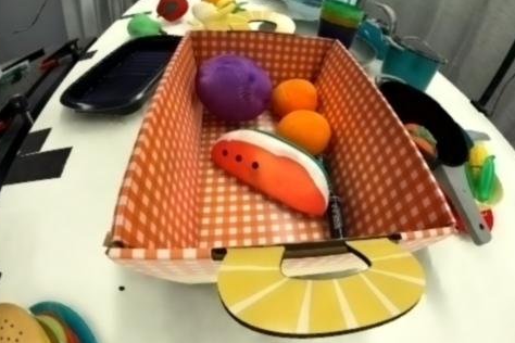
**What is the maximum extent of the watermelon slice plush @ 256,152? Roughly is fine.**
11 centimeters

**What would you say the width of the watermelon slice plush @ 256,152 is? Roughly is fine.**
5 centimeters

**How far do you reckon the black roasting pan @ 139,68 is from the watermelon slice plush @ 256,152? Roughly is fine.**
31 centimeters

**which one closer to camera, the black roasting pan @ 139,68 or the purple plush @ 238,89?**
the purple plush

